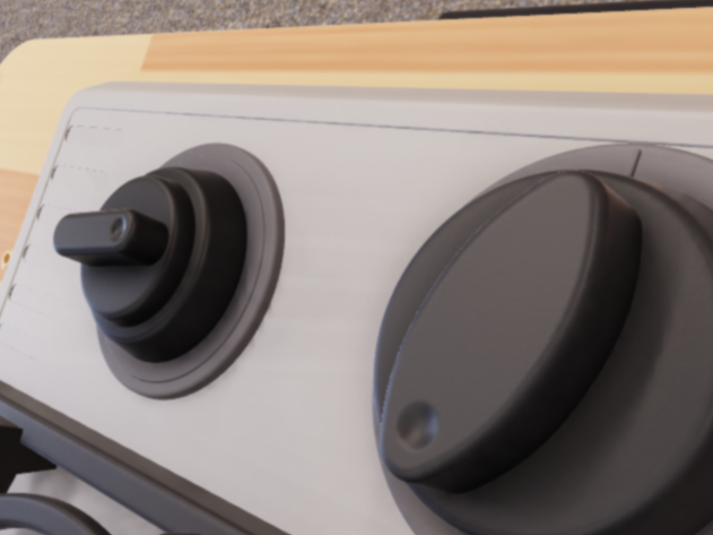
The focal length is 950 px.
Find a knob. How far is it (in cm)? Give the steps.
Position in the image: (170, 298)
Endpoints: (88, 305), (246, 218)
Size in the image = √((246 − 88)² + (305 − 218)²) = 180 px
Actual size ≈ 3.2 cm
Distance = focal length × actual size ÷ size in the image = 950 × 3.2 ÷ 180 = 16.9 cm
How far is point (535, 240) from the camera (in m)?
0.099
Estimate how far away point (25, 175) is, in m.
0.250
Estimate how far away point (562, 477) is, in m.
0.101
